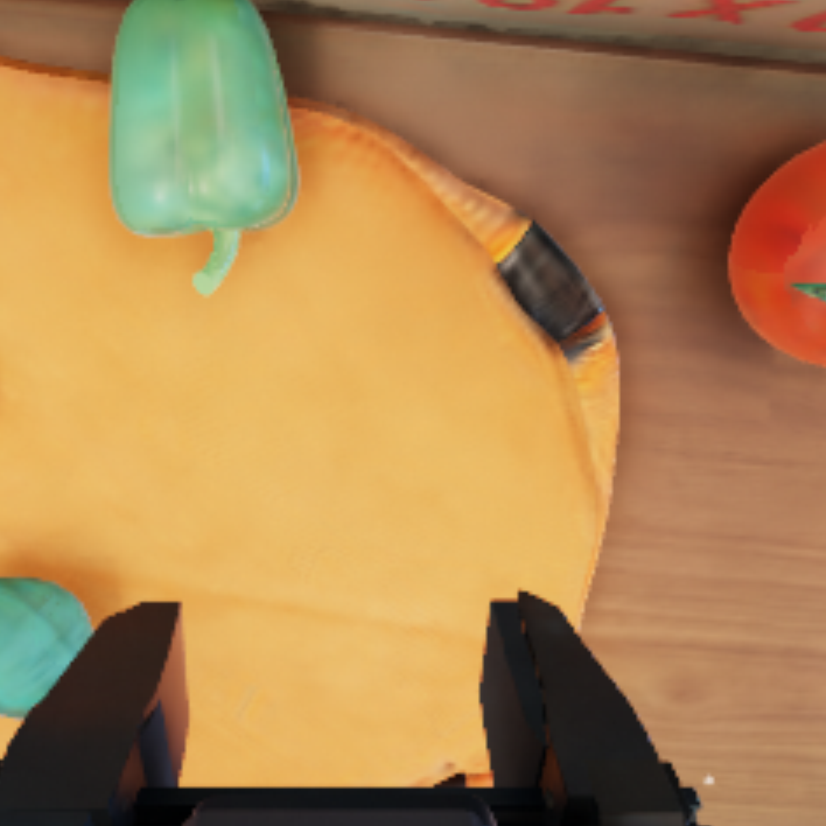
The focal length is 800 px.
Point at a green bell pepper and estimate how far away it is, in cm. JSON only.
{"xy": [201, 124], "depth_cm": 18.8}
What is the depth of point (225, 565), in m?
0.288
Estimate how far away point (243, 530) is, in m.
0.282
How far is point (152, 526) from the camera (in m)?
0.281
